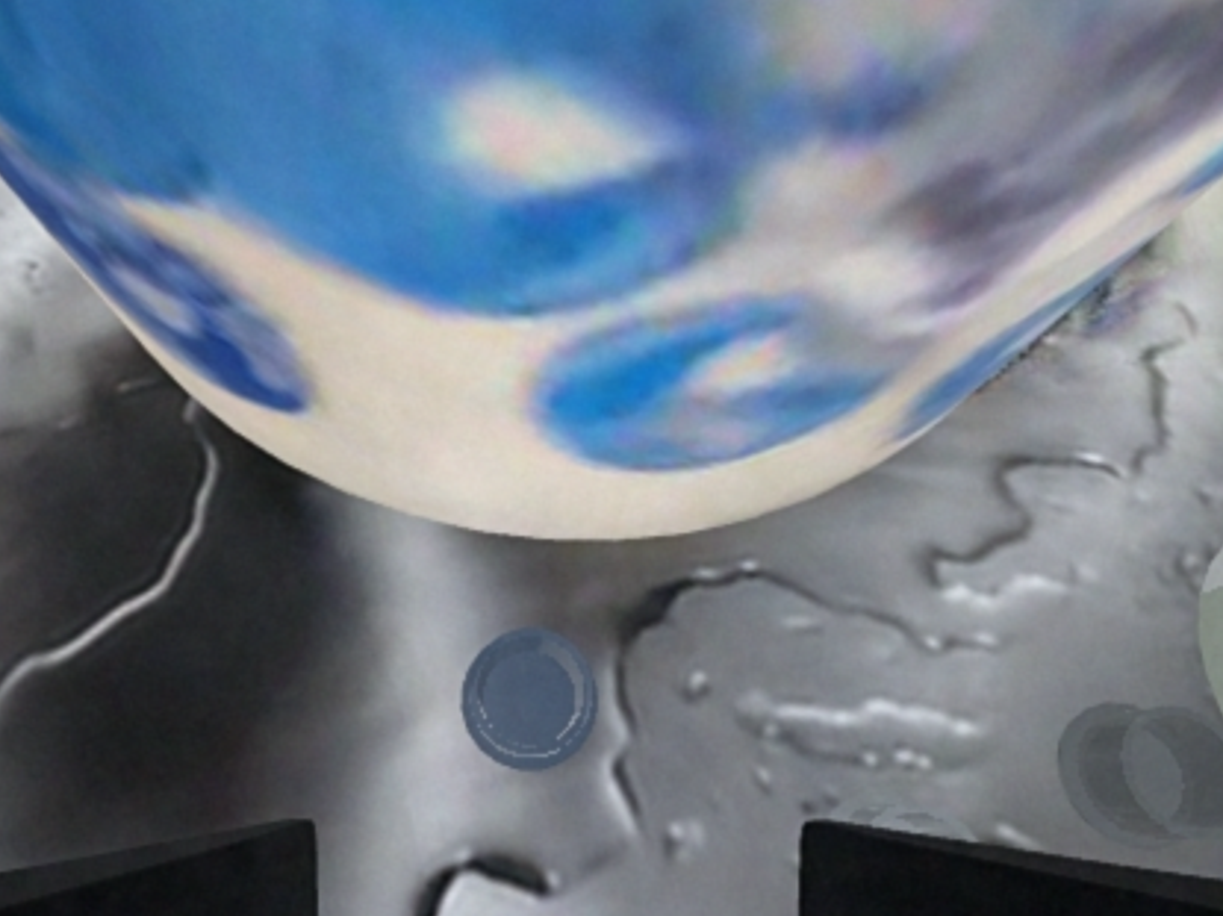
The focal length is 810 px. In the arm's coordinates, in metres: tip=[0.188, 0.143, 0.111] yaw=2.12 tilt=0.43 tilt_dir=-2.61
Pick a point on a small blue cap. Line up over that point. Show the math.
Small blue cap: pixel (523, 684)
Where the gripper would land: (536, 853)
Error right in the image ≈ -0.002 m
Error up in the image ≈ 0.026 m
Image right, in the arm's axes = (cos(yaw), sin(yaw)) = (cos(2.12), sin(2.12)) = (-0.522, 0.853)
Image up, in the arm's axes = (-sin(yaw), cos(yaw)) = (-0.853, -0.522)
Move = error right * image right + error up * image up = -0.002 * (-0.522, 0.853) + 0.026 * (-0.853, -0.522) = (-0.021, -0.015) m
New position = tip + move = (0.188, 0.143) + (-0.021, -0.015) = (0.167, 0.128) m
Distance to move = sqrt((-0.021)^2 + (-0.015)^2) = 0.026 m
Already lined up (within 0.02 m)? 0.026 >= 0.02, so no
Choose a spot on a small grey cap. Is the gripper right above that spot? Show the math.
Small grey cap: pixel (1141, 758)
Where the gripper would land: (536, 853)
Error right in the image ≈ 0.100 m
Error up in the image ≈ 0.014 m
Image right, in the arm's axes = (cos(yaw), sin(yaw)) = (cos(2.12), sin(2.12)) = (-0.522, 0.853)
Image up, in the arm's axes = (-sin(yaw), cos(yaw)) = (-0.853, -0.522)
Move = error right * image right + error up * image up = 0.100 * (-0.522, 0.853) + 0.014 * (-0.853, -0.522) = (-0.064, 0.078) m
New position = tip + move = (0.188, 0.143) + (-0.064, 0.078) = (0.124, 0.221) m
Distance to move = sqrt((-0.064)^2 + 0.078^2) = 0.101 m
Lined up (within 0.02 m)? 0.101 >= 0.02, so no
